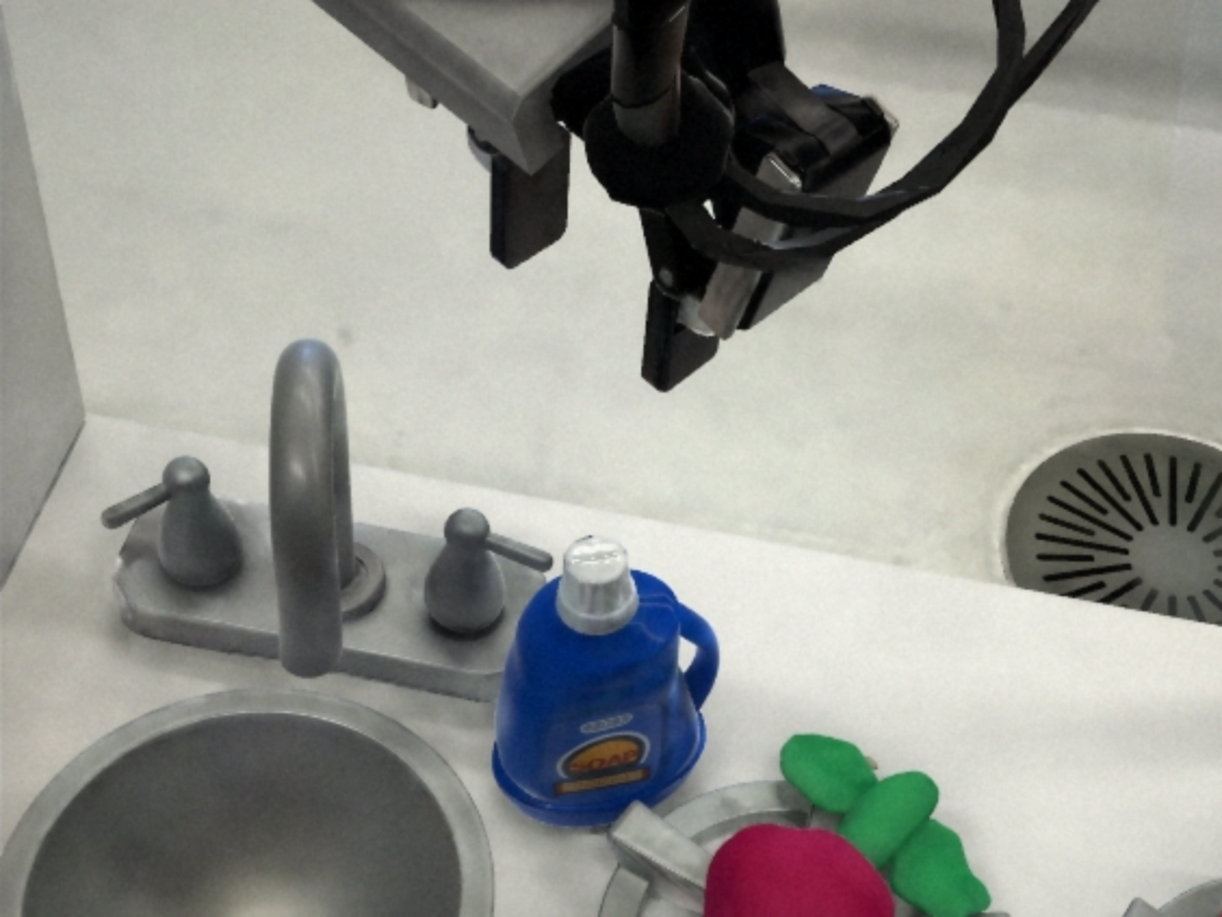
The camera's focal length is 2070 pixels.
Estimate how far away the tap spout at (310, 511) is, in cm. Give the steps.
True size ≈ 10.4 cm
Endpoints: (301, 338), (320, 676)
Apparent size = √((320 - 301)² + (676 - 338)²) = 339 px
Depth = focal length · true size / apparent size = 2070 · 10.4 / 339 = 63.5 cm
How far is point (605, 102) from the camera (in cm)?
30.9
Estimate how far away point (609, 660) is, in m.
0.643
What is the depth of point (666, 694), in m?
0.669
